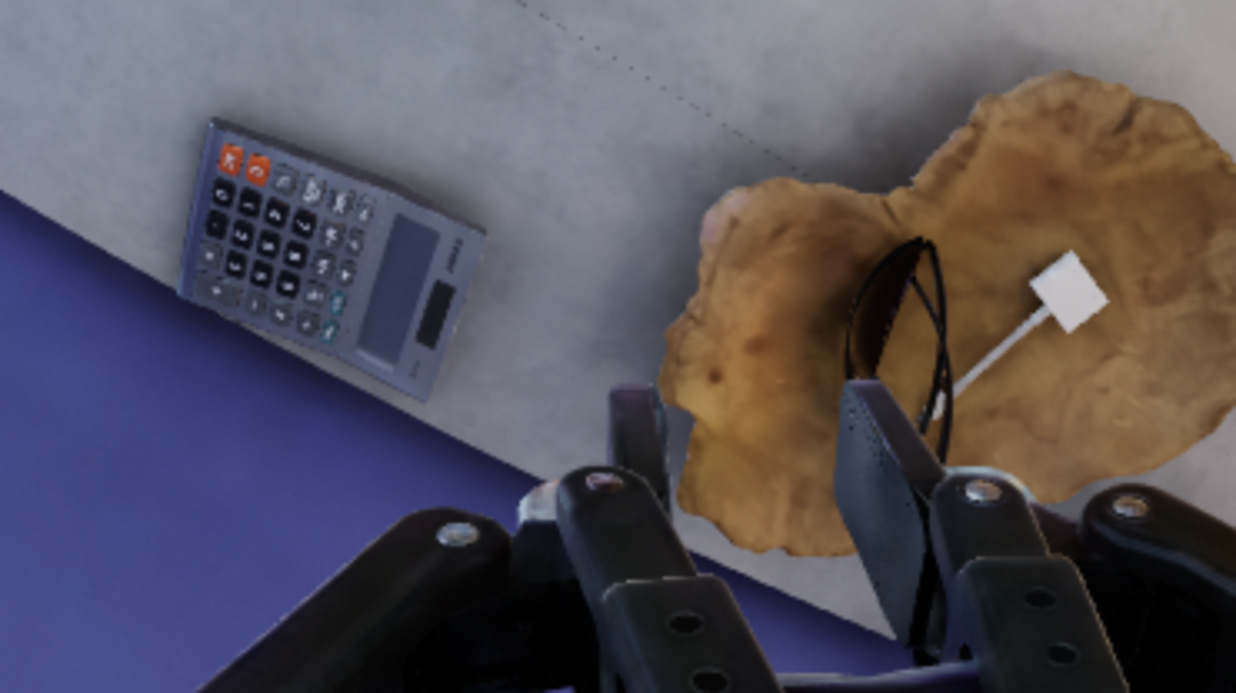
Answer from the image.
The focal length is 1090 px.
- breadth of the gray calculator: 14 cm
- the gray calculator z distance from camera: 49 cm
- real distance the dark sunglasses at (874, 334) to the gray calculator at (354, 234): 24 cm
